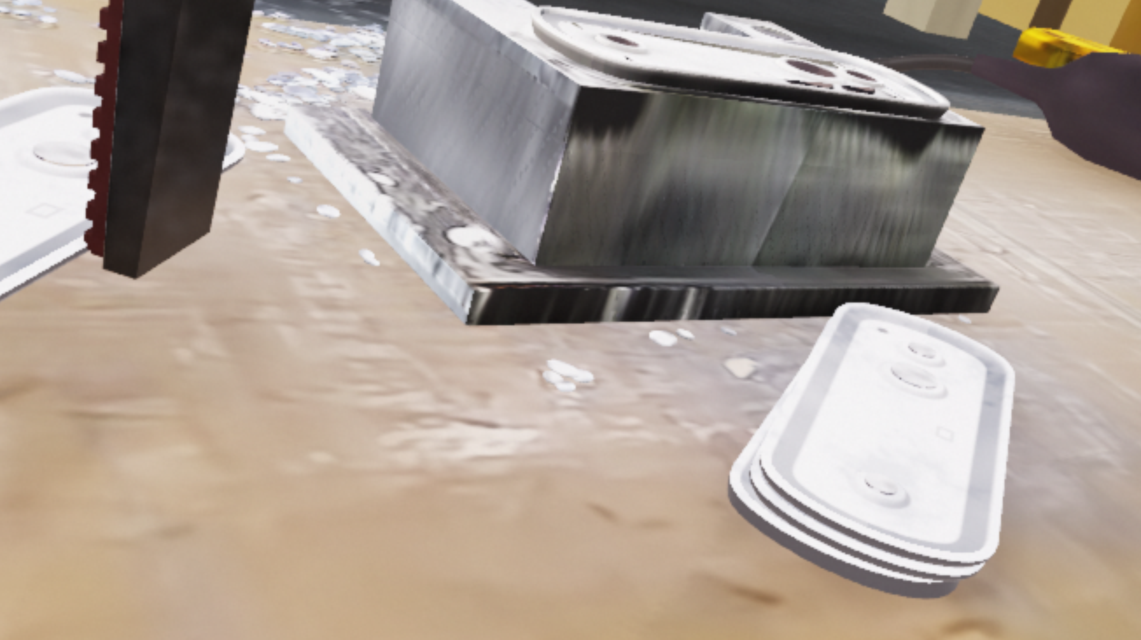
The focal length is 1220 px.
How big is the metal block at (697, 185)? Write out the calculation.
True size ≈ 15.0 cm
Edge pixels: (285, 122), (943, 224)
Size in pixels = √((943 - 285)² + (224 - 122)²) = 666 px
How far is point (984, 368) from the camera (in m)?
0.247
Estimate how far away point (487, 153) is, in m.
0.241
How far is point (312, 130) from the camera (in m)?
0.267
